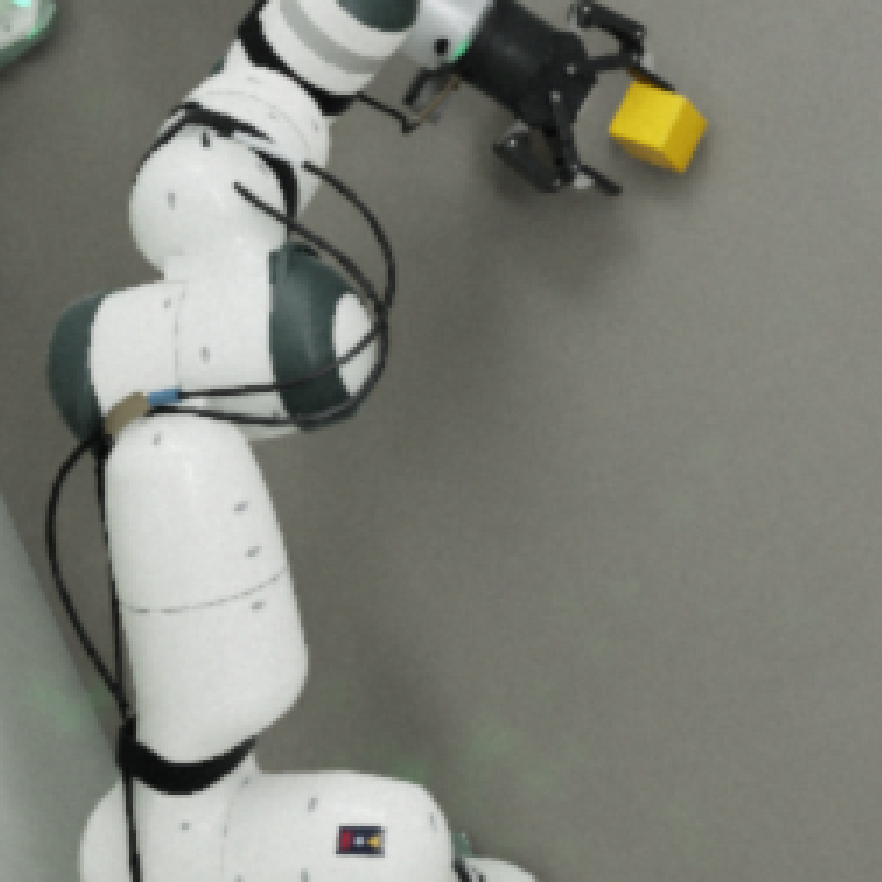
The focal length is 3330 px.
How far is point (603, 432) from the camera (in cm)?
258.3
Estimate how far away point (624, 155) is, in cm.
267.2
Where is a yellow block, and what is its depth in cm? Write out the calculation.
Position in the image: (666, 134)
Opposite edges: (620, 107), (696, 145)
Size in pixels = sqrt((696 - 620)^2 + (145 - 107)^2) = 85 px
Actual size ≈ 6.8 cm
Depth = focal length * actual size / size in pixels = 3330 * 6.8 / 85 = 266.4 cm
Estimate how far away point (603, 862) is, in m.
2.446
